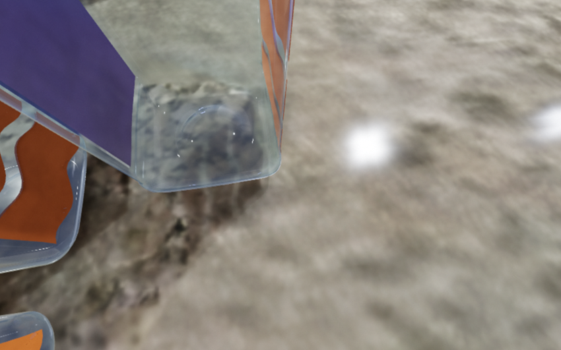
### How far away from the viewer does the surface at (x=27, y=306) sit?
Approximately 8.2 cm.

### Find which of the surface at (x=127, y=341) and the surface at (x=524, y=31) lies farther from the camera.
The surface at (x=524, y=31).

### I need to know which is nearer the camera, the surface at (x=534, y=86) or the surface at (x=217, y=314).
The surface at (x=217, y=314).

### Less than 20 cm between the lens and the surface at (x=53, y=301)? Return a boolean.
True

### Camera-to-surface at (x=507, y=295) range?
Approximately 9.3 cm.

